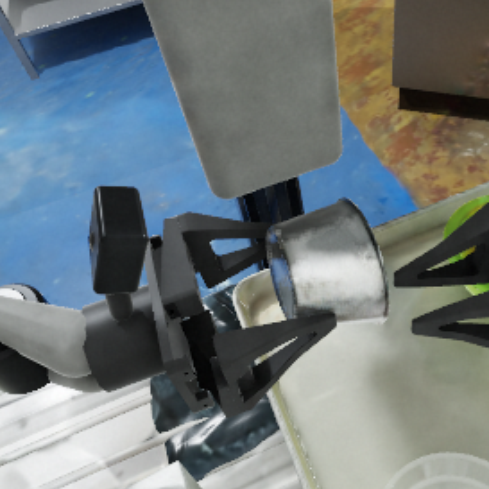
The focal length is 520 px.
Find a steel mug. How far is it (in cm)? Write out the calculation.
Pixel: (303, 265)
Edges: (312, 211), (340, 323)
Apparent span = sqrt((340 - 312)^2 + (323 - 211)^2) = 115 px
Physical span: about 7.3 cm
Depth = focal length * physical span / apparent span = 520 * 7.3 / 115 = 33.0 cm
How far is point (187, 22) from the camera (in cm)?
44.7
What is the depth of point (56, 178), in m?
2.051
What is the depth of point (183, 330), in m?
0.348
